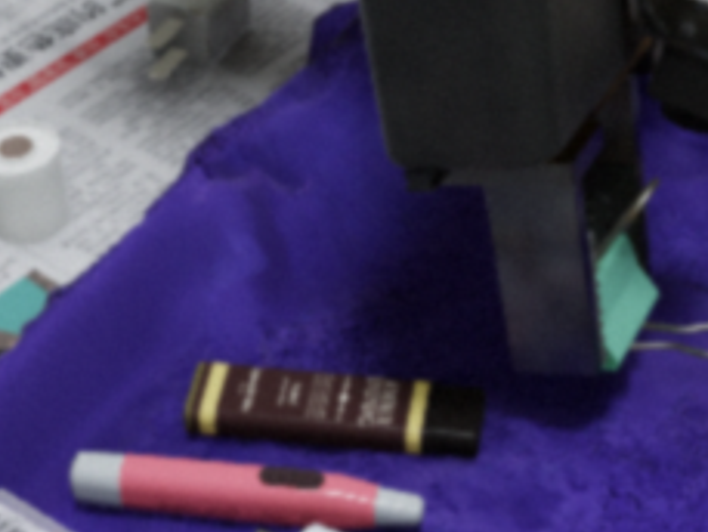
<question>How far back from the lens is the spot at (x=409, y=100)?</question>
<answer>Depth: 45.0 cm.</answer>
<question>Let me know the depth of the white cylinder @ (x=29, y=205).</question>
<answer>61.4 cm, roughly.</answer>
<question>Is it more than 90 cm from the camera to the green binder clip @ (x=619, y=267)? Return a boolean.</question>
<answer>False</answer>
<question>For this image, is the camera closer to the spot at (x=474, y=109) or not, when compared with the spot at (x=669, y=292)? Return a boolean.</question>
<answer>True</answer>
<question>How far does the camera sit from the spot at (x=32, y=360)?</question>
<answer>It's about 53.1 cm away.</answer>
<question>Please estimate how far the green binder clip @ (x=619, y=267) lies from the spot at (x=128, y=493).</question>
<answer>I'd say 14.8 cm.</answer>
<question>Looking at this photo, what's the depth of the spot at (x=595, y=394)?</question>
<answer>About 55.3 cm from the camera.</answer>
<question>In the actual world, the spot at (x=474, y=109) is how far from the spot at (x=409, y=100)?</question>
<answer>Around 1.5 cm, point to point.</answer>
